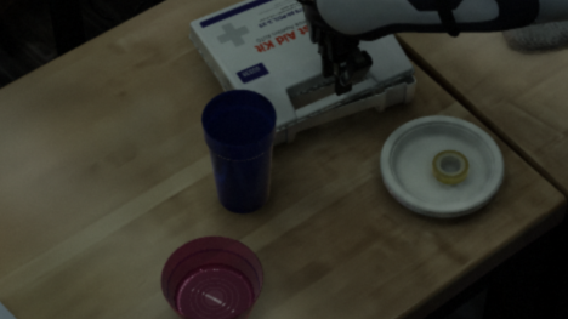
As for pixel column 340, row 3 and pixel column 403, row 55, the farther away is pixel column 403, row 55.
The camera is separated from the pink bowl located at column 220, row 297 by 1.73 meters.
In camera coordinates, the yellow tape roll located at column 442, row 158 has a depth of 1.83 meters.
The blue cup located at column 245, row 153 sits 1.70 meters from the camera.
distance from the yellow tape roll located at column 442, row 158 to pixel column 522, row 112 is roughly 0.15 meters
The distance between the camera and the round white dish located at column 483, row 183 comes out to 1.82 meters.
